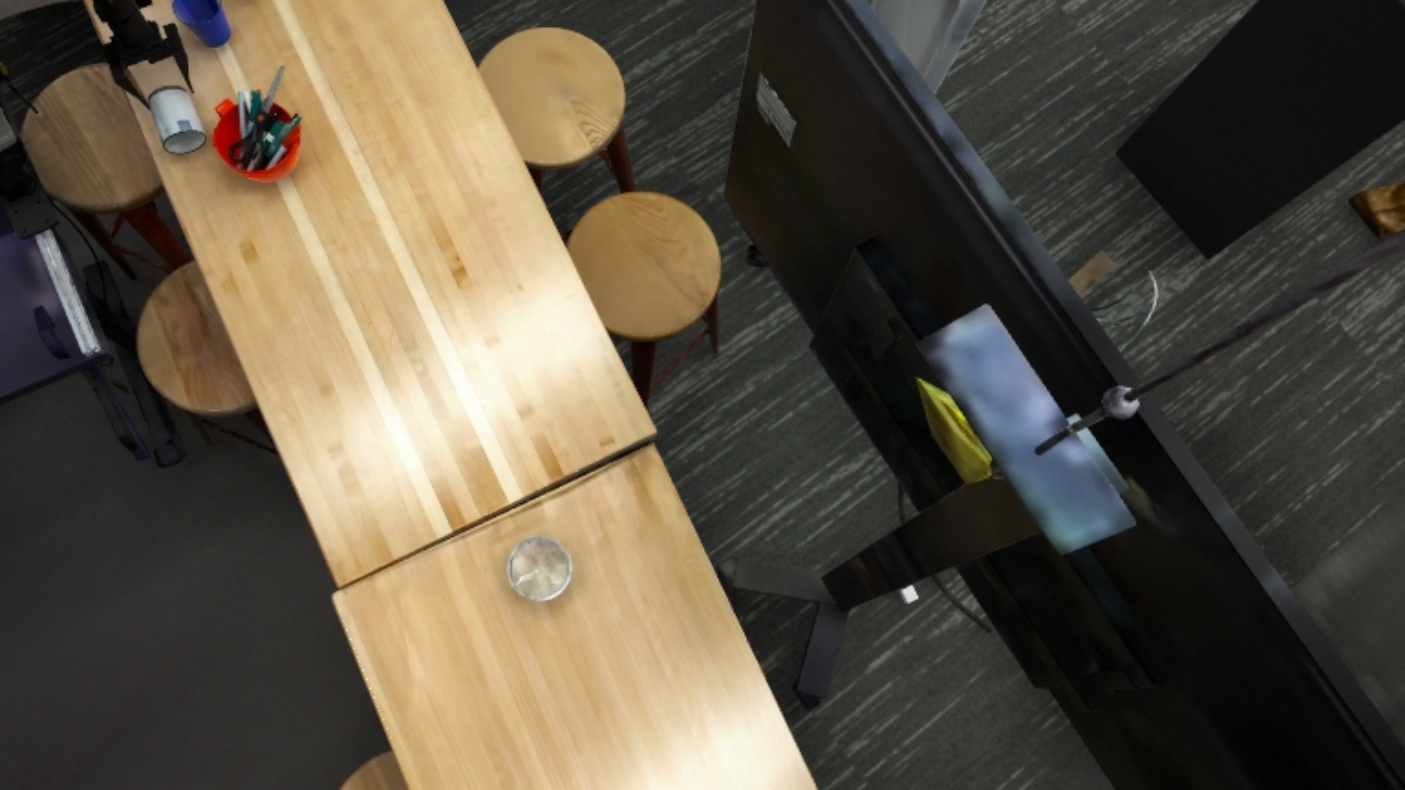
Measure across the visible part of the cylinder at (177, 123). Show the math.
Physical size ≈ 11.9 cm
Opposite edges: (163, 86), (189, 153)
Size in pixels = sqrt((189 - 163)^2 + (153 - 86)^2) = 72 px
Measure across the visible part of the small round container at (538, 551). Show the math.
Physical size ≈ 10.6 cm
Opposite edges: (539, 536), (539, 601)
Size in pixels = 601 - 536 = 65 px
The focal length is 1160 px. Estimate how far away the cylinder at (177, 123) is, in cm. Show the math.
Depth = focal length * physical size / size in pixels = 1160 * 11.9 / 72 = 191.7 cm
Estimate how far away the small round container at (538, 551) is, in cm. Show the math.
Depth = focal length * physical size / size in pixels = 1160 * 10.6 / 65 = 189.2 cm
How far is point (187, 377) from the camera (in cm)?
229.6
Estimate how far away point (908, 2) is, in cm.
253.6
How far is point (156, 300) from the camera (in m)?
2.328
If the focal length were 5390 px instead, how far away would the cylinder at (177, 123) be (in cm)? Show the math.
Depth = focal length * physical size / size in pixels = 5390 * 11.9 / 72 = 890.8 cm
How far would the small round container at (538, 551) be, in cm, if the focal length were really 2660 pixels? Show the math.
Depth = focal length * physical size / size in pixels = 2660 * 10.6 / 65 = 433.8 cm
